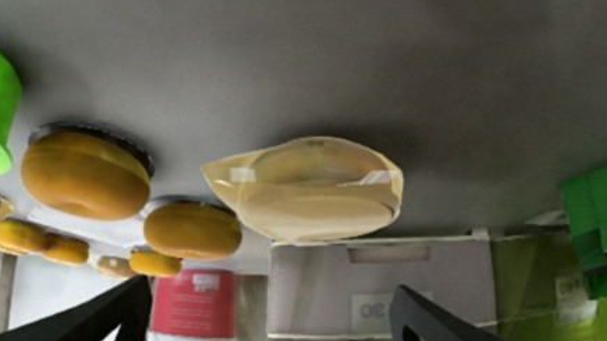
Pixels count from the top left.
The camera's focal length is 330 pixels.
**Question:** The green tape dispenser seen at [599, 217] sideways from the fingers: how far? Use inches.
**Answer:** 10.0 in to the right, approximately.

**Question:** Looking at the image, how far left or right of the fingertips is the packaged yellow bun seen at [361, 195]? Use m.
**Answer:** 0.039 m to the right to line up with the packaged yellow bun seen at [361, 195].

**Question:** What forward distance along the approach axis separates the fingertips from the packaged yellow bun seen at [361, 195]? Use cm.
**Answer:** It's 4.3 cm.

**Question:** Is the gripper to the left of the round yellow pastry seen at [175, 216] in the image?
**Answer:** No.

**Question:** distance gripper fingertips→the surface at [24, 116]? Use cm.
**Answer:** Approximately 16.3 cm.

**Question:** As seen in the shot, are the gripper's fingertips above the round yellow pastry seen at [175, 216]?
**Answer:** No.

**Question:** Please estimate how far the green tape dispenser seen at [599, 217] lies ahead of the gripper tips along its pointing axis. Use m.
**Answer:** It's 0.061 m.

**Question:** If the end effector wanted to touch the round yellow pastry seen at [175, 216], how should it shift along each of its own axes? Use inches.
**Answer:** Using the gripper's own axes, the move from the fingertips to the round yellow pastry seen at [175, 216] is 3.0 in to the left, 1.6 in down and 5.0 in forward.

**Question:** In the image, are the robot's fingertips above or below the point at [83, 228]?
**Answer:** In the image, the robot's fingertips are below the point at [83, 228].

